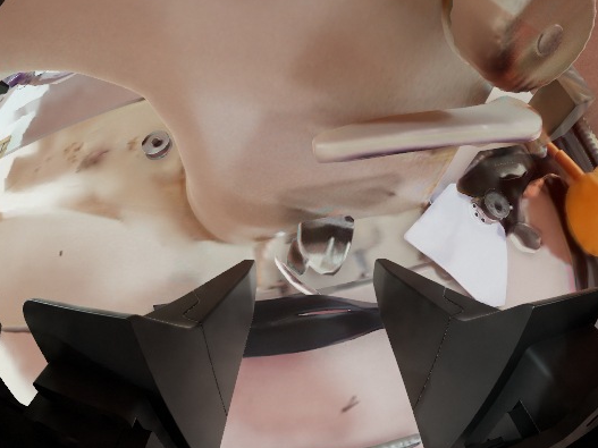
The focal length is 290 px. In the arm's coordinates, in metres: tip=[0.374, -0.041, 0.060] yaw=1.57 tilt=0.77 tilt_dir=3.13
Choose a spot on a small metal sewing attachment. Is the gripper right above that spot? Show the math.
Small metal sewing attachment: pixel (334, 237)
Going straight down, the gripper lands at: (311, 287)
Error right in the image ≈ 0.012 m
Error up in the image ≈ 0.026 m
Image right, in the arm's axes = (cos(yaw), sin(yaw)) = (cos(1.57), sin(1.57)) = (0.001, 1.000)
Image up, in the arm's axes = (-sin(yaw), cos(yaw)) = (-1.000, 0.001)
Move = error right * image right + error up * image up = 0.012 * (0.001, 1.000) + 0.026 * (-1.000, 0.001) = (-0.026, 0.012) m
Target = tip + move = (0.374, -0.041) + (-0.026, 0.012) = (0.348, -0.029) m
Length of the move = sqrt((-0.026)^2 + 0.012^2) = 0.029 m
Lined up (within 0.02 m)? 0.029 >= 0.02, so no
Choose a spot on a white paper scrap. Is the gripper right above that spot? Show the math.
White paper scrap: pixel (478, 265)
Going straight down, the gripper lands at: (311, 287)
Error right in the image ≈ 0.099 m
Error up in the image ≈ 0.009 m
Image right, in the arm's axes = (cos(yaw), sin(yaw)) = (cos(1.57), sin(1.57)) = (0.001, 1.000)
Image up, in the arm's axes = (-sin(yaw), cos(yaw)) = (-1.000, 0.001)
Move = error right * image right + error up * image up = 0.099 * (0.001, 1.000) + 0.009 * (-1.000, 0.001) = (-0.009, 0.099) m
Target = tip + move = (0.374, -0.041) + (-0.009, 0.099) = (0.365, 0.058) m
Length of the move = sqrt((-0.009)^2 + 0.099^2) = 0.099 m
Lined up (within 0.02 m)? 0.099 >= 0.02, so no
